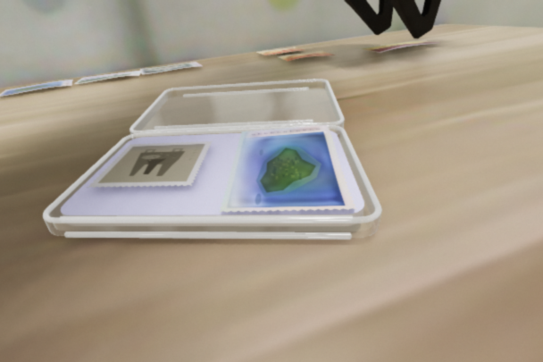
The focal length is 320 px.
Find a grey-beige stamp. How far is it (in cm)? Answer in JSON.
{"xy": [155, 165], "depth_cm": 9.5}
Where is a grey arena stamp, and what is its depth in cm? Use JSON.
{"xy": [159, 70], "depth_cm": 26.8}
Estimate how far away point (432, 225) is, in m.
0.072
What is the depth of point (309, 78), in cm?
20.4
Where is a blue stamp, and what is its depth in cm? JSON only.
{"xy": [286, 155], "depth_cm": 9.4}
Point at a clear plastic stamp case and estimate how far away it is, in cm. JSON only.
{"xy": [229, 101], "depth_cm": 15.8}
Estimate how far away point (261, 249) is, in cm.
7.0
